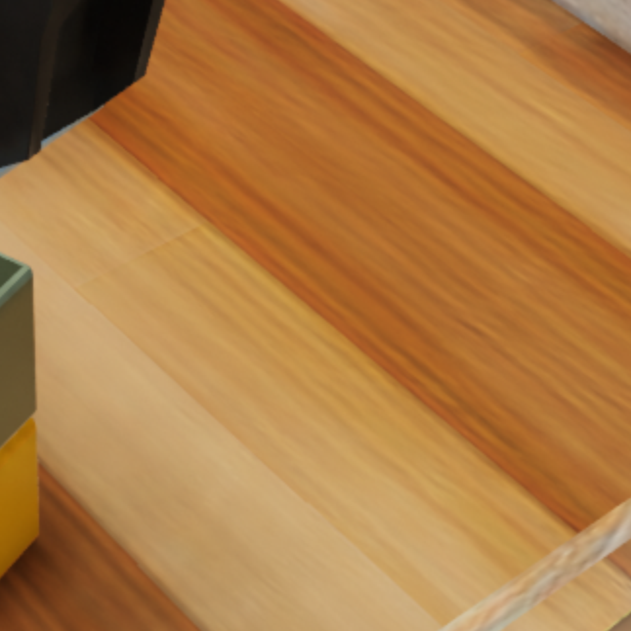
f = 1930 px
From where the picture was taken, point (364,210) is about 14.7 in away.
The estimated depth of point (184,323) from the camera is 13.7 in.
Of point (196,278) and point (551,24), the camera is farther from point (551,24).
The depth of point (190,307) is 13.8 in.
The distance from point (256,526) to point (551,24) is 6.3 in.
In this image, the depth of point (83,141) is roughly 15.0 in.
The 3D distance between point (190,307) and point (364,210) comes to 1.7 in.
